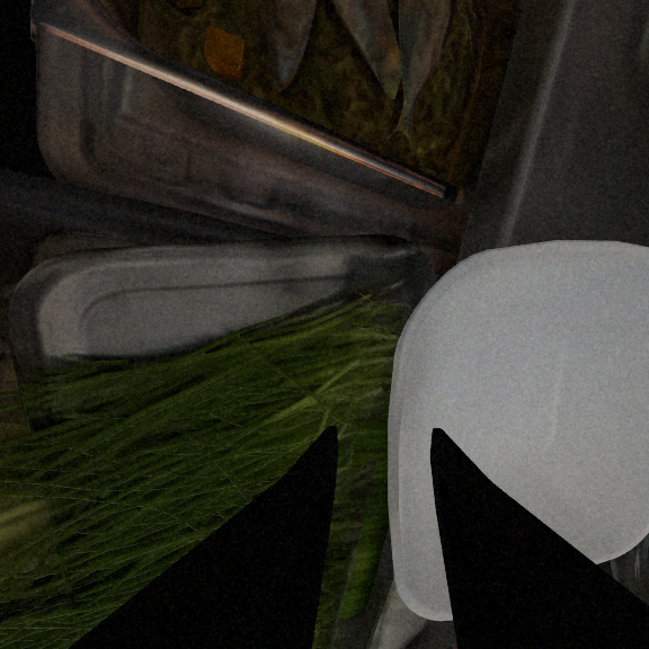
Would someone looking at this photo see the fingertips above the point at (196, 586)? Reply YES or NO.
YES
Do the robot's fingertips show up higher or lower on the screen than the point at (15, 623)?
higher
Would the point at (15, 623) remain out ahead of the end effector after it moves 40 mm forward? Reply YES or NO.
NO
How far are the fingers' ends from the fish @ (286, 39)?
238 mm
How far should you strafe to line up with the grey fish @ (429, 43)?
right by 27 mm
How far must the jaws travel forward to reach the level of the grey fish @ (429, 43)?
166 mm
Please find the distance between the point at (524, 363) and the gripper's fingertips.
103 mm
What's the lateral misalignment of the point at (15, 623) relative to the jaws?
left by 259 mm
